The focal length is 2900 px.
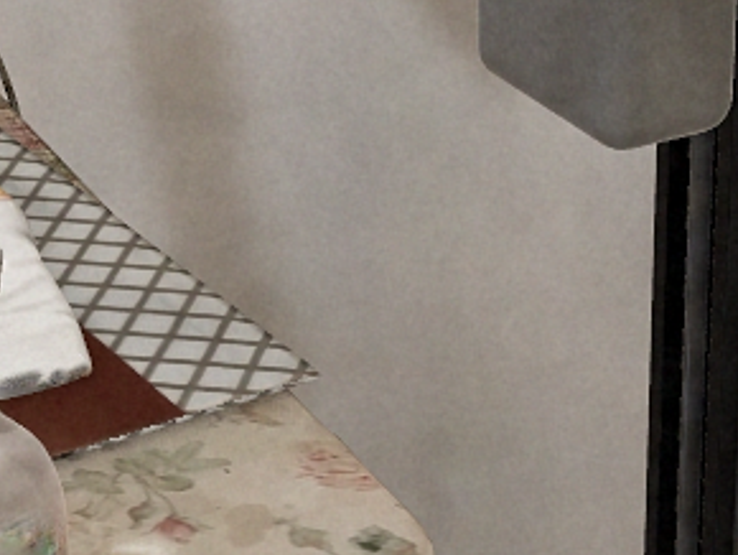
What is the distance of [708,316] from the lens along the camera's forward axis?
6.193ft

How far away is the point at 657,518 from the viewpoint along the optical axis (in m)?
1.977

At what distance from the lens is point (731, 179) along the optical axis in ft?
5.905

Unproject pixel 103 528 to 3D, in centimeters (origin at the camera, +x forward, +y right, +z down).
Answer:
(137.7, -12.7, 12.0)

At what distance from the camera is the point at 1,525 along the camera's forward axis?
3.929 feet

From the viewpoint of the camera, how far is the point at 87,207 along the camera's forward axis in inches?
66.94

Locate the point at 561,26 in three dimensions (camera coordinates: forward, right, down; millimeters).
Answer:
(1709, 112, -146)

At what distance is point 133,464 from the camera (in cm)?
143.2

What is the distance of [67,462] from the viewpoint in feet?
4.713

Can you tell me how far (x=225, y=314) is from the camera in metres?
1.567

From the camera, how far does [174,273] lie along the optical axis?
1.615 metres

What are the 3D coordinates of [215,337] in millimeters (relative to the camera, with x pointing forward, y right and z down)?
(1543, -82, 32)
